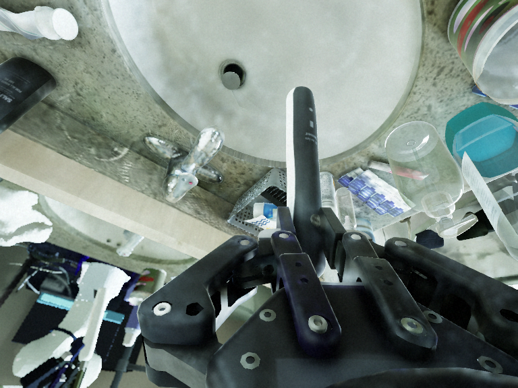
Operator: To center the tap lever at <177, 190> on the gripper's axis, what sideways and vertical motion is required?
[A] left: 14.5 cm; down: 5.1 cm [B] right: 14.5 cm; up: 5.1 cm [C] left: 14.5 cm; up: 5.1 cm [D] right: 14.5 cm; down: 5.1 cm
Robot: [A]
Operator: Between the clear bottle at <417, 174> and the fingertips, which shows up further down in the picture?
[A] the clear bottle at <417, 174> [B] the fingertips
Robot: [B]
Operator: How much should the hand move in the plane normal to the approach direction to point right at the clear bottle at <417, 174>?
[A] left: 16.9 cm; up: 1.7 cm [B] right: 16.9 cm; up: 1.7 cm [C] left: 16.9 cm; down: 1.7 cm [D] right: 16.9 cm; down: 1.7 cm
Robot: [D]
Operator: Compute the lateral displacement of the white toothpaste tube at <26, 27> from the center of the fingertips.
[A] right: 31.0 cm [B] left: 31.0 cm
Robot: [B]
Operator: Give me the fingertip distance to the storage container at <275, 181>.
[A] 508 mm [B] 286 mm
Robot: [B]
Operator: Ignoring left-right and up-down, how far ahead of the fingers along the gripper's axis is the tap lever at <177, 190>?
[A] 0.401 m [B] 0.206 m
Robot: [B]
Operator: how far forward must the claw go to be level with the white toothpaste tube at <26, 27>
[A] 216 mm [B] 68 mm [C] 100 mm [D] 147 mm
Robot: [A]
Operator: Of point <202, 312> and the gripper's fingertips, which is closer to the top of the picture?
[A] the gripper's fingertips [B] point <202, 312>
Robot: [A]
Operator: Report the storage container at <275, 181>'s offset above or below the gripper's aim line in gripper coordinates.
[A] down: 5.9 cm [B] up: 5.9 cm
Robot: [A]
